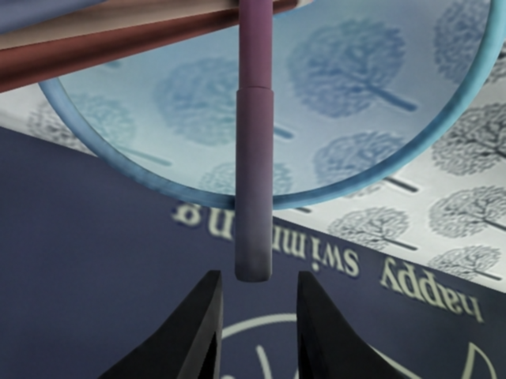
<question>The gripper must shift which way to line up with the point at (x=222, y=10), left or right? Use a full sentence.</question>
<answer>Aligning the TCP with the point at (x=222, y=10) requires a shift to the left.</answer>
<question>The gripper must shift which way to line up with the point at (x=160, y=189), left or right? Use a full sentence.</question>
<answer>Aligning the TCP with the point at (x=160, y=189) requires a shift to the left.</answer>
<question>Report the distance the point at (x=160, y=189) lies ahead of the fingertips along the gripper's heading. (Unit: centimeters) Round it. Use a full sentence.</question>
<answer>Along where the gripper points, the separation between its tips and the point at (x=160, y=189) is 1 cm.</answer>
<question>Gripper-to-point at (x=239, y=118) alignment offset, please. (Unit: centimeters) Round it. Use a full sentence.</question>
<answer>Lining the jaws up with the point at (x=239, y=118) requires a translation of 1 cm to the left and 4 cm up.</answer>
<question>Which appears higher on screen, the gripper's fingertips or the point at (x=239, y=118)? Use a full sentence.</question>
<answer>In the shot, the point at (x=239, y=118) appears higher than the gripper's fingertips.</answer>
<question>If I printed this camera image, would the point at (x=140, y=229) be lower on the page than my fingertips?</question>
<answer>No.</answer>
